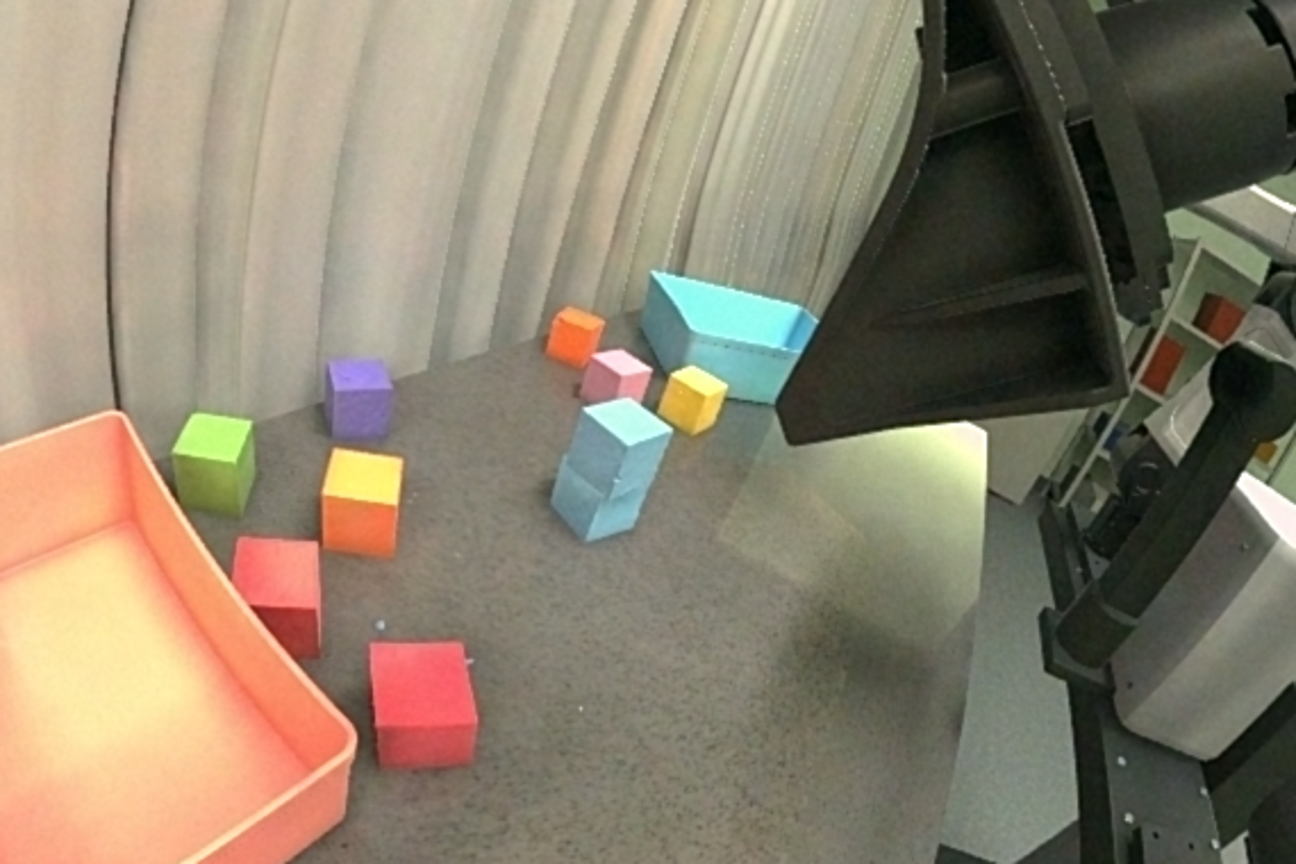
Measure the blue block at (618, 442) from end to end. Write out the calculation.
Physical span ≈ 8.4 cm
Opposite edges: (589, 484), (643, 408)
Span in the image = √((643 − 589)² + (484 − 408)²) = 93 px
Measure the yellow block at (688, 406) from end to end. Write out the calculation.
Physical span ≈ 8.3 cm
Opposite edges: (678, 427), (705, 373)
Span in the image = √((705 − 678)² + (427 − 373)²) = 60 px
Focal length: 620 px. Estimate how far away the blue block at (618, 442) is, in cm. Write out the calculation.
Distance = focal length × physical span / span in the image = 620 × 8.4 / 93 = 56.0 cm
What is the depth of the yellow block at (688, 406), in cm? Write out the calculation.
Distance = focal length × physical span / span in the image = 620 × 8.3 / 60 = 85.8 cm
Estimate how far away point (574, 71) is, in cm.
73.6
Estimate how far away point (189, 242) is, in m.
0.39
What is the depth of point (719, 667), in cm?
47.4
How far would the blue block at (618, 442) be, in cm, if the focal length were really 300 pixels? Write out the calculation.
Distance = focal length × physical span / span in the image = 300 × 8.4 / 93 = 27.1 cm
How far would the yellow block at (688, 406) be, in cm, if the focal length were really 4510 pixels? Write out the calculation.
Distance = focal length × physical span / span in the image = 4510 × 8.3 / 60 = 623.9 cm
